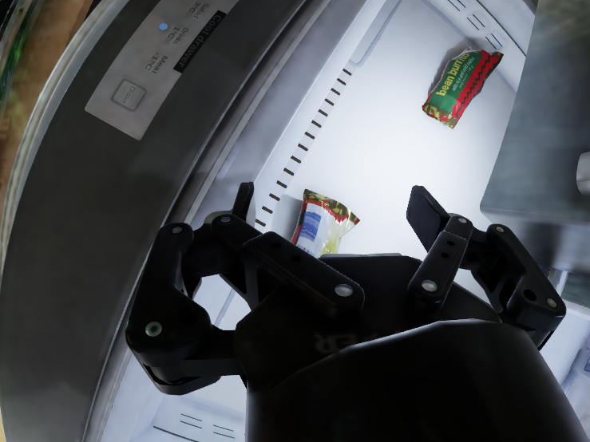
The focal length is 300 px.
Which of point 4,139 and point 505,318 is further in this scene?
point 4,139

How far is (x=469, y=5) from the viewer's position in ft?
1.046

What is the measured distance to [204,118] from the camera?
0.547 feet

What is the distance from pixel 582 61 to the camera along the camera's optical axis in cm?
13.6

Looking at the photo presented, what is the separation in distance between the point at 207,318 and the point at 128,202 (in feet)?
0.396

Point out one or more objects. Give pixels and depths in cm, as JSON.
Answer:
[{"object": "green red food pack", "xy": [464, 76], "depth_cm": 33.7}]

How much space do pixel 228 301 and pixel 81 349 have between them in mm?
192

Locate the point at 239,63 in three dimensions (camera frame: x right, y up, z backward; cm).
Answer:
(-3.4, 9.7, -16.8)

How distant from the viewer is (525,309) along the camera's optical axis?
0.075 m

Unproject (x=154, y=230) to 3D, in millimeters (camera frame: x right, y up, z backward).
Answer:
(-84, -6, -167)

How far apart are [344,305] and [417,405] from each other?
40 millimetres

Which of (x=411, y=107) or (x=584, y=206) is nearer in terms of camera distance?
(x=584, y=206)

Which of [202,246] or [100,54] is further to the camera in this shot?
[100,54]

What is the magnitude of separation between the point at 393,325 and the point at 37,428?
306mm

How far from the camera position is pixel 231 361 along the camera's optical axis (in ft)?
0.240

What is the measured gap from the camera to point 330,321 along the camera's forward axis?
0.077m

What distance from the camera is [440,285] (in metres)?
0.079

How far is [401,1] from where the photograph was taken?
348 mm
